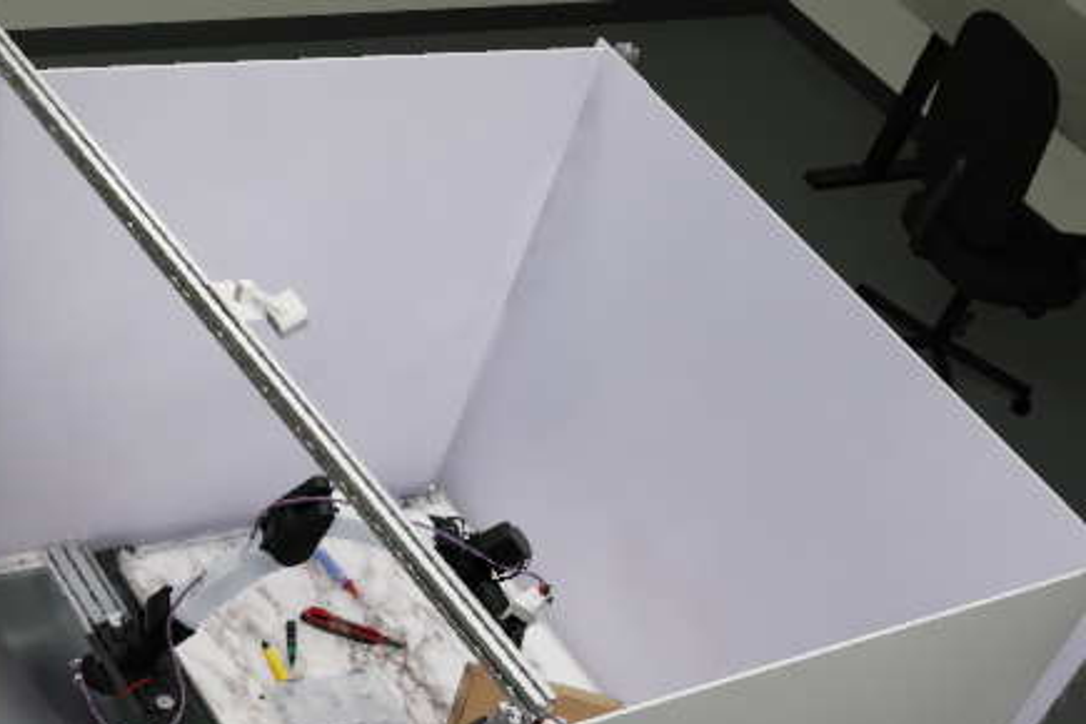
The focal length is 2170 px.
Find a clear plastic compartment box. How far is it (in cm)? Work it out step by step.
Pixel: (370, 722)
Edge pixels: (279, 722), (398, 702)
Span in pixels = √((398 - 279)² + (722 - 702)²) = 121 px
Actual span ≈ 20.8 cm
Depth = focal length × actual span / span in pixels = 2170 × 20.8 / 121 = 373.0 cm
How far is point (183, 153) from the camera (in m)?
3.256
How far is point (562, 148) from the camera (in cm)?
368.3
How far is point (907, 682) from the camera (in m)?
2.746
